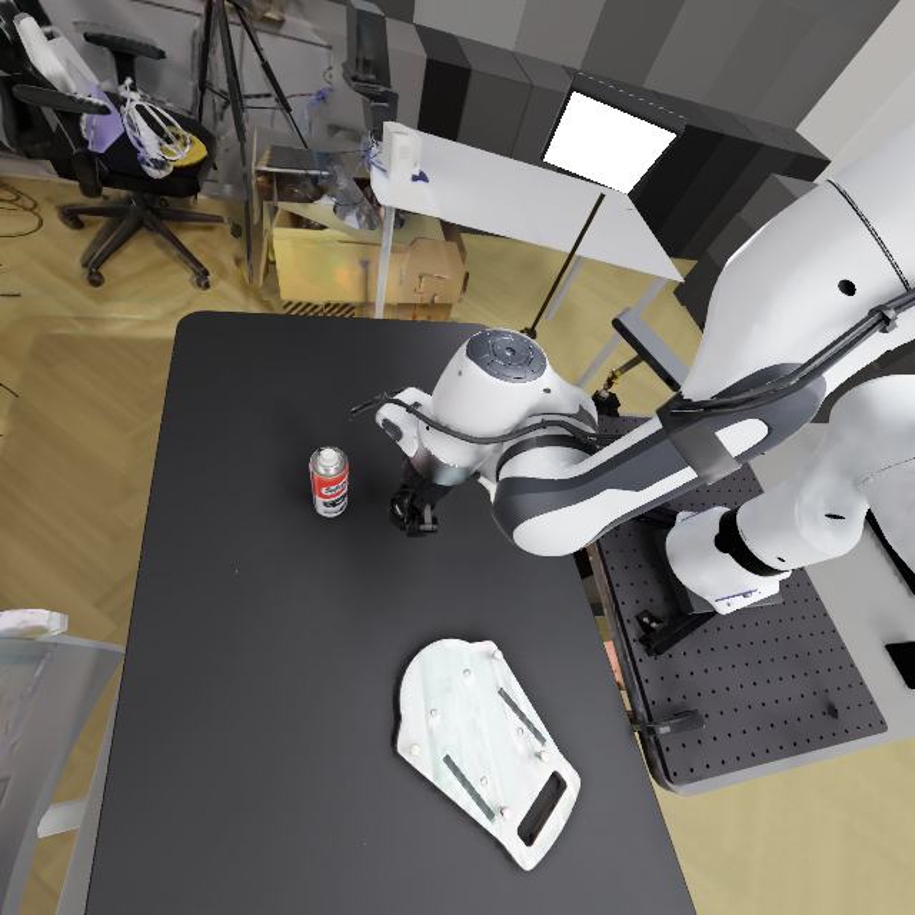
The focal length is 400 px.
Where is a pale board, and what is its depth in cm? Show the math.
Position in the image: (455, 688)
Edge pixels: (409, 664), (570, 814)
Span in pixels = √((570 - 409)² + (814 - 664)²) = 220 px
True span ≈ 28.4 cm
Depth = focal length × true span / span in pixels = 400 × 28.4 / 220 = 51.6 cm
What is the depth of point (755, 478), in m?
0.94
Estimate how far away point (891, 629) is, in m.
0.84
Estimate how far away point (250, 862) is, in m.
0.45
